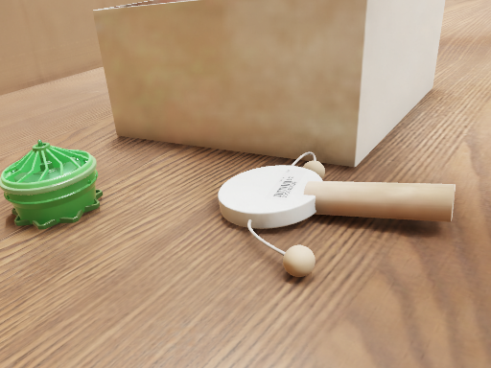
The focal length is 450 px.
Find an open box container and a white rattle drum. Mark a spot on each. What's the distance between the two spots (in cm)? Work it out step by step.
Open box container: pixel (314, 34), depth ≈ 23.0 cm
White rattle drum: pixel (275, 185), depth ≈ 21.6 cm
Difference across the image ≈ 8.2 cm
Depth difference = 23.0 - 21.6 = 1.4 cm
Total distance = sqrt(difference across the image^2 + depth difference^2) = sqrt(8.2^2 + 1.4^2) = 8.3 cm
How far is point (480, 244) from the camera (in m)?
0.17
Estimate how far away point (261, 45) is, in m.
0.25
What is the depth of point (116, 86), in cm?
33.3
